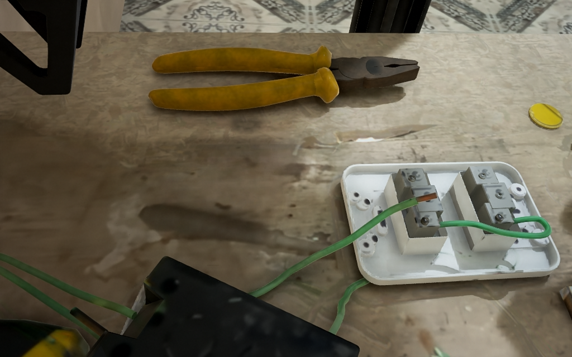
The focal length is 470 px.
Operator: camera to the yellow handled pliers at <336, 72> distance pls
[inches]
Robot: 13.8 in
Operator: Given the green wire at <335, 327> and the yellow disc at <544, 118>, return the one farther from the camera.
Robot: the yellow disc
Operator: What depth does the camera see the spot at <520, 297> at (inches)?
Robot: 10.9 in
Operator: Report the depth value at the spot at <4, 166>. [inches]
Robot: 12.0 in
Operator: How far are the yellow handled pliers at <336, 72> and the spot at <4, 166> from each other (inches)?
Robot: 9.2 in
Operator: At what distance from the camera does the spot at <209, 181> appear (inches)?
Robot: 12.1 in
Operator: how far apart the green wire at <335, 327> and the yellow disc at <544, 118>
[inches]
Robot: 9.5 in
